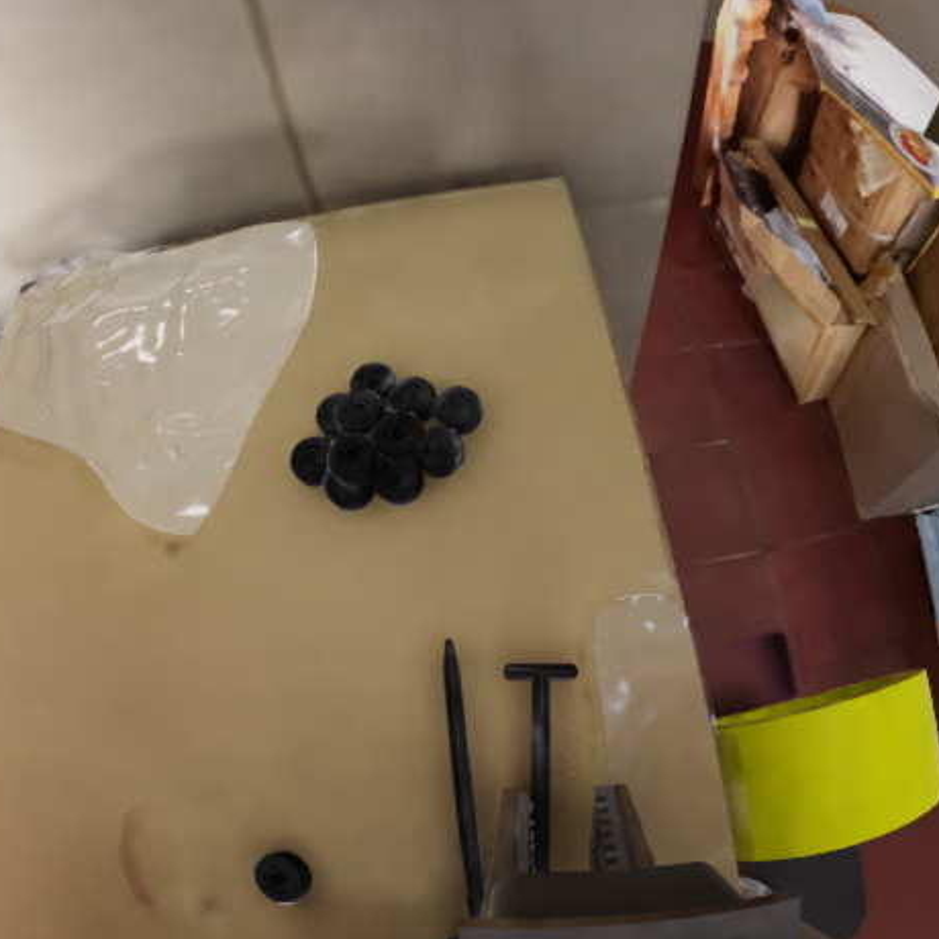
Question: What is the depth value of the empty clear plastic bag seen at column 125, row 354?
Answer: Approximately 17.6 cm

Question: Determine the vertical component, in the gripper camera image, of the empty clear plastic bag seen at column 125, row 354's offset from the gripper's pointing line.
Answer: Up 11.1 cm

Question: How far forward along the gripper's axis does the spot at column 182, row 686 sit relative to the gripper's fingertips?
Answer: Approximately 3.5 cm

